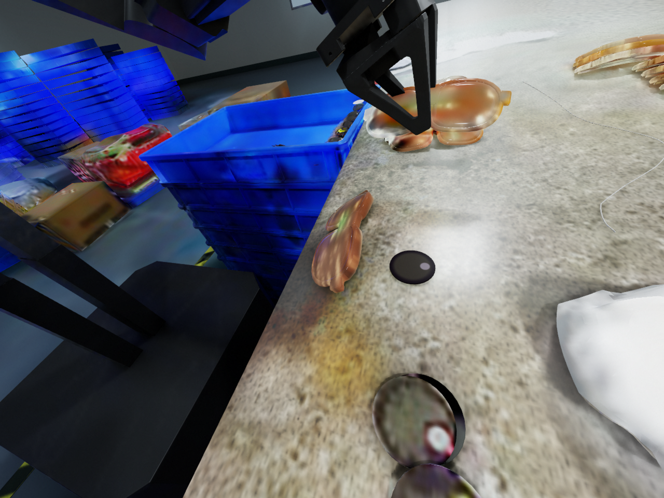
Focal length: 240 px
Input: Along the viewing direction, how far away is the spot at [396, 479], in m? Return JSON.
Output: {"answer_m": 0.108}
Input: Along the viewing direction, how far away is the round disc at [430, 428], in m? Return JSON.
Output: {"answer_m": 0.113}
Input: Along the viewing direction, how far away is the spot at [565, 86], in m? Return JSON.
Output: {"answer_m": 0.376}
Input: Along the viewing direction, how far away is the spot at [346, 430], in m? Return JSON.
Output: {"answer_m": 0.123}
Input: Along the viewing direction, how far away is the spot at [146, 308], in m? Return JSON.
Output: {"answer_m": 0.713}
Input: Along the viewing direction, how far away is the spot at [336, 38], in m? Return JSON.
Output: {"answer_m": 0.165}
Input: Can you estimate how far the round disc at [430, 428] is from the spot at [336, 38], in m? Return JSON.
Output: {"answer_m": 0.239}
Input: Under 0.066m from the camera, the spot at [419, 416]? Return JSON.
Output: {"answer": false}
